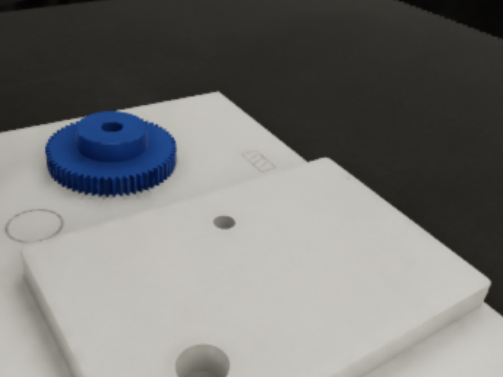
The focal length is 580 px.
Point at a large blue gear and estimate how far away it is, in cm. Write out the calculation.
Pixel: (76, 157)
Edges: (45, 154), (176, 154)
Apparent size = 176 - 45 = 131 px
Actual size ≈ 6.2 cm
Depth = focal length · actual size / apparent size = 580 · 6.2 / 131 = 27.5 cm
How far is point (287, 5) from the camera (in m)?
0.576
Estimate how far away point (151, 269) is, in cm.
21.4
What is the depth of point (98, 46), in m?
0.433
